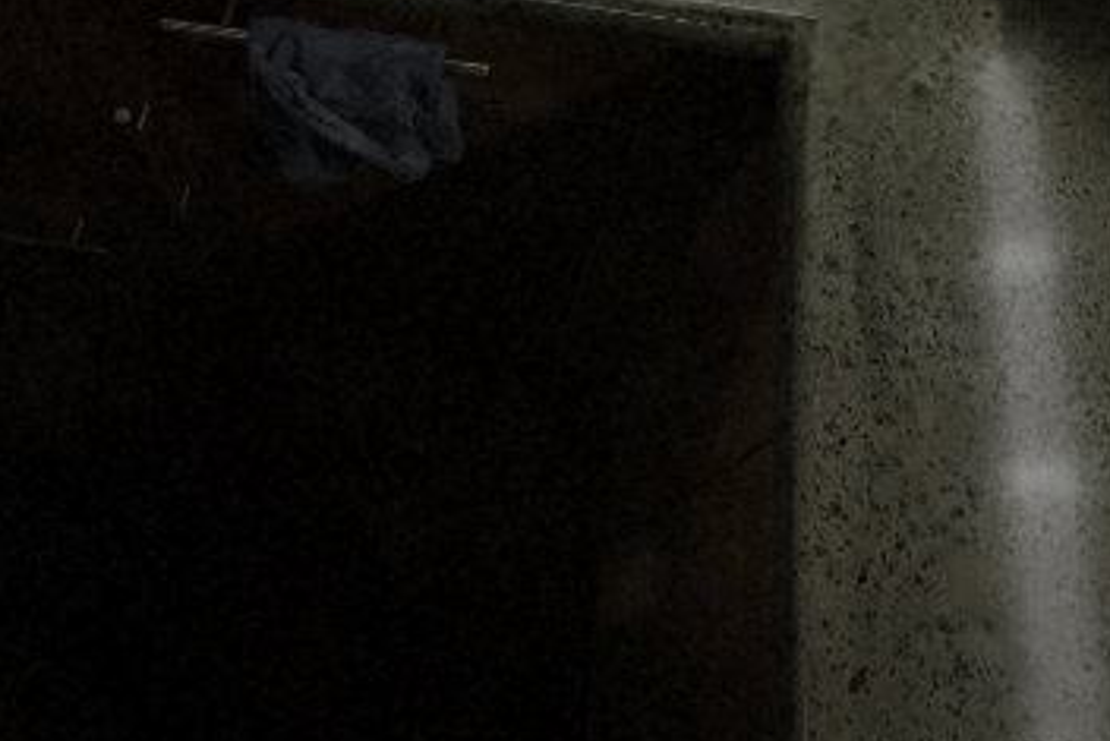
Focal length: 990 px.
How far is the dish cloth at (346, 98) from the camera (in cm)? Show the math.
Actual span ≈ 13.2 cm
Edge pixels: (252, 104), (457, 91)
Span in pixels = √((457 − 252)² + (104 − 91)²) = 205 px
Distance = focal length × actual span / span in pixels = 990 × 13.2 / 205 = 63.7 cm
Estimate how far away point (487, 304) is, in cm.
106.3
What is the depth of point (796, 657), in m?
0.407
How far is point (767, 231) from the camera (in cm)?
62.8
